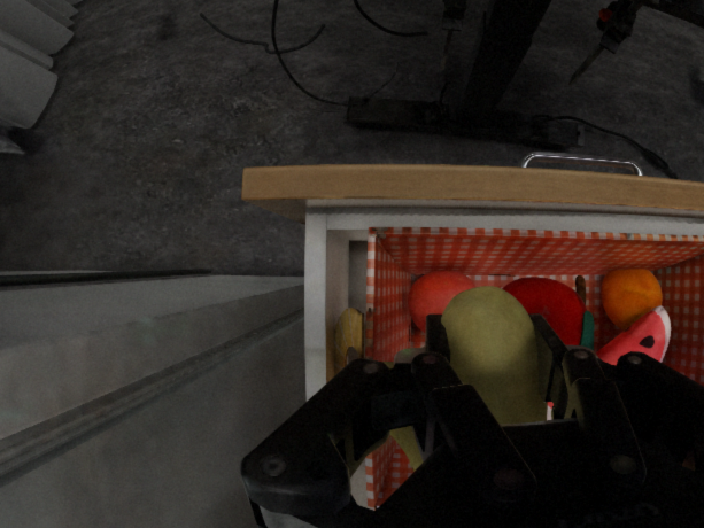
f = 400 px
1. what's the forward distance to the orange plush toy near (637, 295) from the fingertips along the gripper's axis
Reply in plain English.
The approach depth from the fingertips to the orange plush toy near (637, 295) is about 10.6 cm.
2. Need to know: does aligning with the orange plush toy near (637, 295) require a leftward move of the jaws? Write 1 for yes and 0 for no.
0
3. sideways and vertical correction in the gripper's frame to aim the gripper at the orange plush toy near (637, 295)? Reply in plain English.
To center the orange plush toy near (637, 295) on the tool axis, the gripper moves 14.7 cm right and 2.5 cm down.
